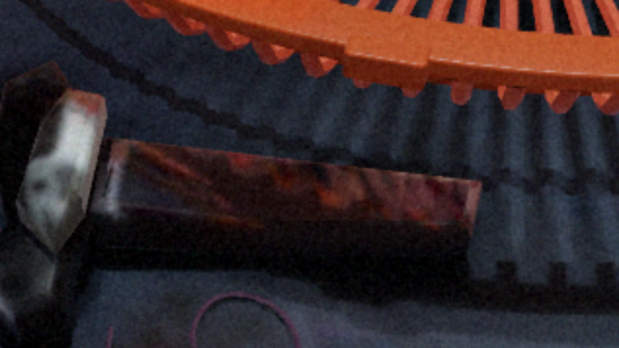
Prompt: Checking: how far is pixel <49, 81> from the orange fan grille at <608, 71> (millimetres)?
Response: 104

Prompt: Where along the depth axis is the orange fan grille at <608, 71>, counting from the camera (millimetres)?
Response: 174

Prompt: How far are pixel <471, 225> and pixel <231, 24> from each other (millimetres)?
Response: 55

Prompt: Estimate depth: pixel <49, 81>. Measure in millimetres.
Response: 231

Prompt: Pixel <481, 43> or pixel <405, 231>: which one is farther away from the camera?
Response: pixel <405, 231>

